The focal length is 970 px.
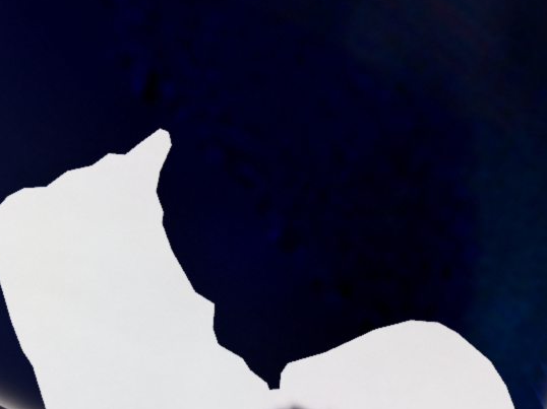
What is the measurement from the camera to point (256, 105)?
324 mm

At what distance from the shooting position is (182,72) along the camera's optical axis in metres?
0.321

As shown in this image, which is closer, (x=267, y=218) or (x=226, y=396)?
(x=226, y=396)

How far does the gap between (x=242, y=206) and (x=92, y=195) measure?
0.069m

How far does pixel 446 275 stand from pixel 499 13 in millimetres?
98

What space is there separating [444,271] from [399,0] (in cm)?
10.3

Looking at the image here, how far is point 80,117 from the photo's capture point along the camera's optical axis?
335mm

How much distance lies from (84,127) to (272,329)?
10.5 cm

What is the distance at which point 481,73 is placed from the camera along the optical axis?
308 mm

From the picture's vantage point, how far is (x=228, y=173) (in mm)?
339

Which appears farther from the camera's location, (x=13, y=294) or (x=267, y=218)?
(x=267, y=218)

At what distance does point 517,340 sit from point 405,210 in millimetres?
67

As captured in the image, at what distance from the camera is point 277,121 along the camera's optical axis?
0.326 meters

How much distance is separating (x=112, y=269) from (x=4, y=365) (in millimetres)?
127

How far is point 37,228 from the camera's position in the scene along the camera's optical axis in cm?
30.2

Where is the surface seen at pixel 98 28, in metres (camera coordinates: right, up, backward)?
(-0.058, 0.059, -0.319)

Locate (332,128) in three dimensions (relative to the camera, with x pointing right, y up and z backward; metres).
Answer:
(0.020, 0.025, -0.324)

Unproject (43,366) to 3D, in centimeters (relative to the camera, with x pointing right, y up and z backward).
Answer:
(-7.5, -5.3, -30.9)

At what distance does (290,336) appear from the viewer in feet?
1.214

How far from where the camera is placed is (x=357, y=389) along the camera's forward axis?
30.1cm
